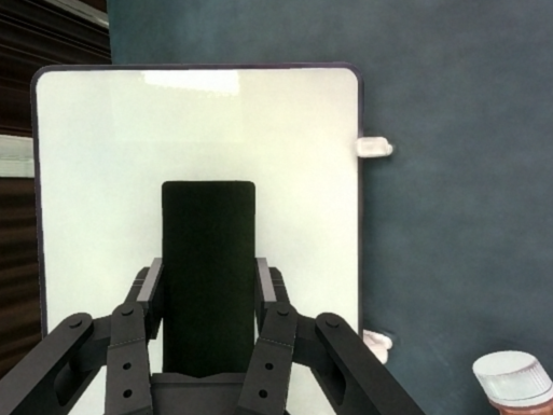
Operator: Compute the norm of the vector from the surface at (137, 235) to the folding stand located at (372, 144). I need it in cm. Answer in JSON.
Robot: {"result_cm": 17.0}
Operator: Estimate how far from the lens the surface at (137, 235) is. I need it in cm. Answer in JSON.
Robot: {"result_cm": 18.9}
Operator: Which is the closer of the two, the surface at (45, 373) or the folding stand located at (372, 144)? Answer in JSON.
Robot: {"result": "surface at (45, 373)"}
Operator: closer to camera: the surface at (353, 302) or the surface at (249, 284)? Answer in JSON.
Robot: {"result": "surface at (249, 284)"}
Operator: Would you say the surface at (41, 271) sits under 30 centimeters away from the camera? Answer in JSON.
Robot: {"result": true}
Operator: Out of the surface at (154, 375) and the surface at (102, 93), which is closer in? Answer in JSON.
Robot: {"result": "surface at (154, 375)"}
Operator: I'm wondering how far the surface at (249, 284) is from the surface at (41, 271). I need it in cm. Answer in JSON.
Robot: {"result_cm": 14.8}
